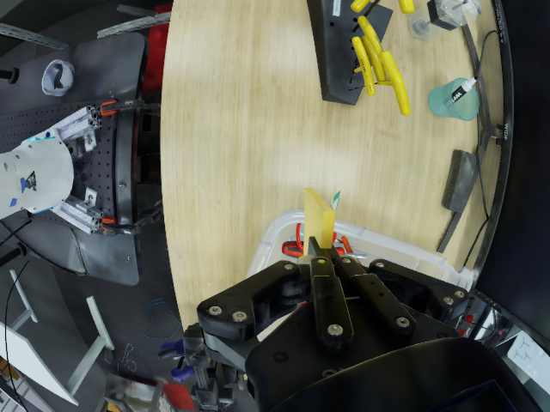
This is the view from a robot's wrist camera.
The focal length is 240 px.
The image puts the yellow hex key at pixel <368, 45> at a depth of 23.2 cm.
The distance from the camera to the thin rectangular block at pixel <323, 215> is 14.2 cm.
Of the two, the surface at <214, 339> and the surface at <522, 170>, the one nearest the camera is the surface at <214, 339>.
